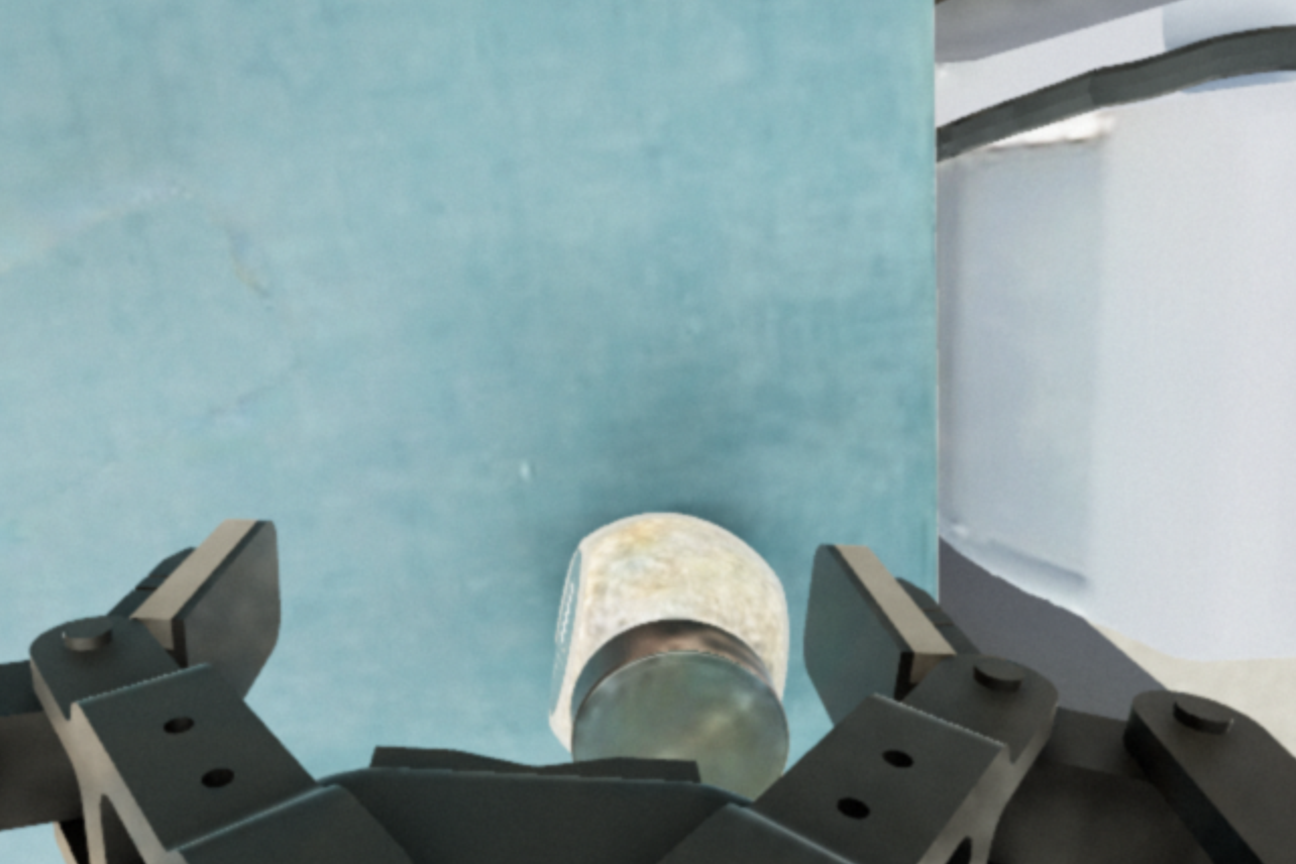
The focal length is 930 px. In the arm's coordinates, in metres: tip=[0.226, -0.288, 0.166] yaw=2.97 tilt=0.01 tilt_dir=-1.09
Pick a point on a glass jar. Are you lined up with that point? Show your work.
Glass jar: at (727, 582)
Where the gripper would land: (555, 355)
Gap right in the image ~ 0.058 m
Gap up in the image ~ -0.059 m
Image right, in the arm's axes = (cos(yaw), sin(yaw)) = (cos(2.97), sin(2.97)) = (-0.985, 0.171)
Image up, in the arm's axes = (-sin(yaw), cos(yaw)) = (-0.171, -0.985)
Move = gap right * image right + gap up * image up = 0.058 * (-0.985, 0.171) + (-0.059) * (-0.171, -0.985) = (-0.047, 0.068) m
Target = tip + move = (0.226, -0.288) + (-0.047, 0.068) = (0.179, -0.220) m
Distance to move = sqrt((-0.047)**2 + 0.068**2) = 0.083 m
Lined up (within 0.02 m)? 0.083 >= 0.02, so no
